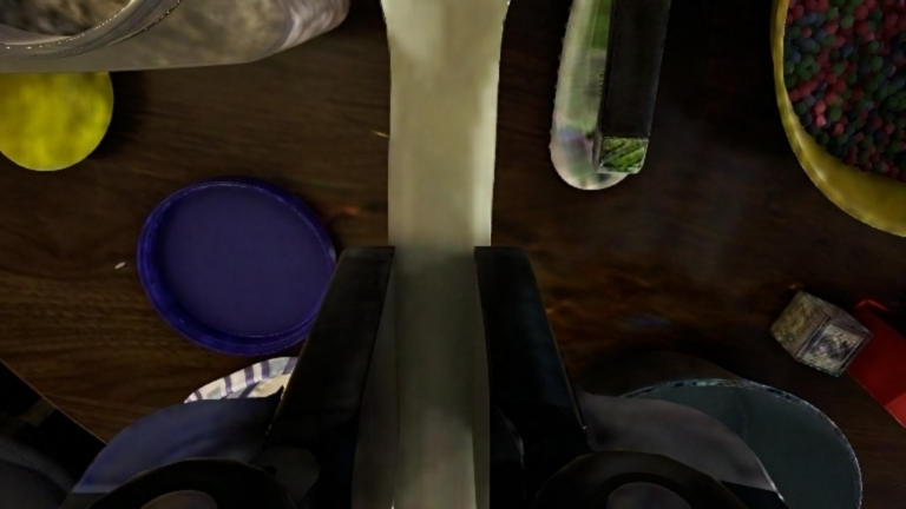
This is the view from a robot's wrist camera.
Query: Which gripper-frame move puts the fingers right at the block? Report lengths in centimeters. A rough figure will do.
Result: Right 18 centimetres; down 12 centimetres; forward 20 centimetres
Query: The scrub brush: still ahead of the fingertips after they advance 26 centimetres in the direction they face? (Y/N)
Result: N
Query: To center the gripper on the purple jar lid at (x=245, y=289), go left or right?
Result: Left
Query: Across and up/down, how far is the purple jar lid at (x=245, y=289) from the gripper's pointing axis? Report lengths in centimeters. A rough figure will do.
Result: Left 11 centimetres; down 10 centimetres
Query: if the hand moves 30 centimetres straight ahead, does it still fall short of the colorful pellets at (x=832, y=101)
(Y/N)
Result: N
